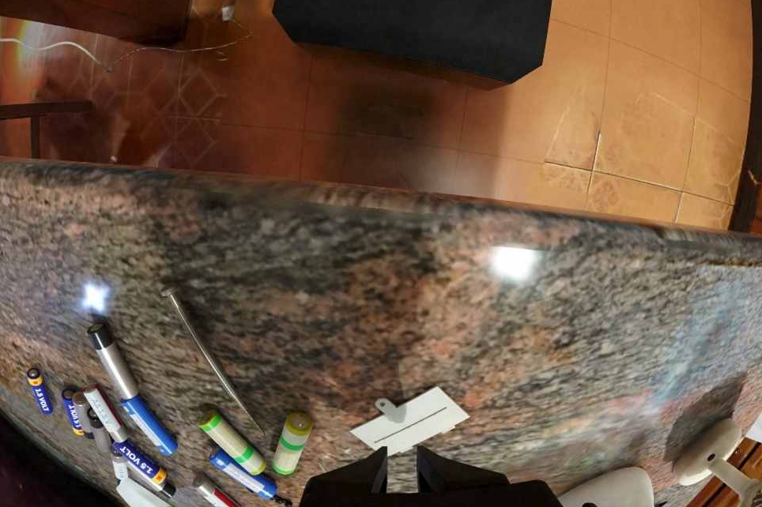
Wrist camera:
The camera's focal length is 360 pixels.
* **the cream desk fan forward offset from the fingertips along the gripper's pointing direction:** 0.04 metres
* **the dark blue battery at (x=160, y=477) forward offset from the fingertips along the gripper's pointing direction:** 0.05 metres
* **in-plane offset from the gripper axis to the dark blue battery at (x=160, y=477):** left 0.19 metres and down 0.08 metres
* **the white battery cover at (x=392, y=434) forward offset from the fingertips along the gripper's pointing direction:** 0.02 metres
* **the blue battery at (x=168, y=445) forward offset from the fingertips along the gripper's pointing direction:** 0.03 metres
